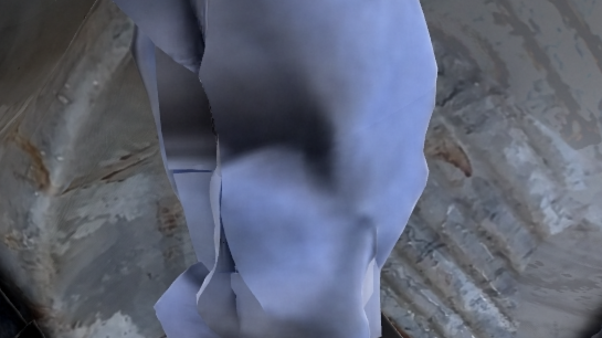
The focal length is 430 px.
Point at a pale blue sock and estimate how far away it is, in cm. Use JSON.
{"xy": [331, 74], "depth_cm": 4.4}
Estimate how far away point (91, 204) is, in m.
0.27
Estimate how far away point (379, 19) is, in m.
0.04
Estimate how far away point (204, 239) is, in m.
0.06
